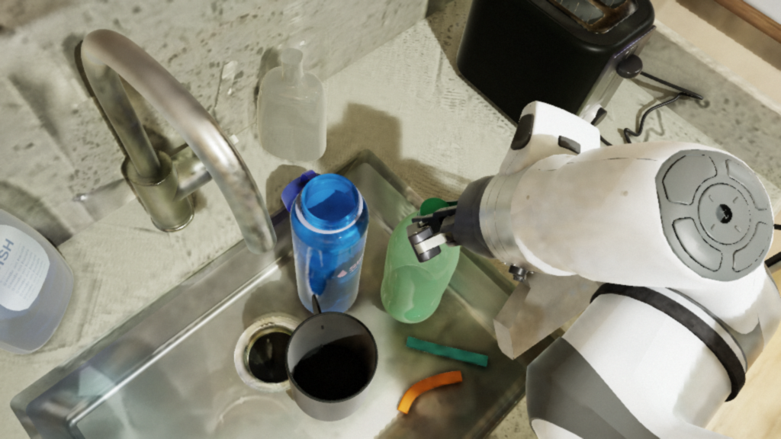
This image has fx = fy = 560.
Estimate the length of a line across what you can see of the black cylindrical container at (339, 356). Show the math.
Actual size ≈ 10.6 cm
Edge pixels: (287, 342), (369, 385)
Apparent size = sqrt((369 - 287)^2 + (385 - 342)^2) = 93 px
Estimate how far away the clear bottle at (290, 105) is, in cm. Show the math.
Actual size ≈ 8.8 cm
Edge pixels: (257, 105), (327, 105)
Apparent size = 327 - 257 = 70 px
Depth = focal length * actual size / apparent size = 560 * 8.8 / 70 = 70.4 cm
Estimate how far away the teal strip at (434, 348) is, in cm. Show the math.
Actual size ≈ 12.2 cm
Edge pixels: (406, 341), (487, 361)
Apparent size = sqrt((487 - 406)^2 + (361 - 341)^2) = 83 px
Depth = focal length * actual size / apparent size = 560 * 12.2 / 83 = 82.3 cm
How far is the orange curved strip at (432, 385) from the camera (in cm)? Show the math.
Actual size ≈ 10.4 cm
Edge pixels: (397, 407), (458, 370)
Apparent size = sqrt((458 - 397)^2 + (407 - 370)^2) = 71 px
Depth = focal length * actual size / apparent size = 560 * 10.4 / 71 = 82.0 cm
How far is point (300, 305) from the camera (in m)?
0.843
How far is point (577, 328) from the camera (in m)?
0.357
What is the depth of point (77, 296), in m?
0.662
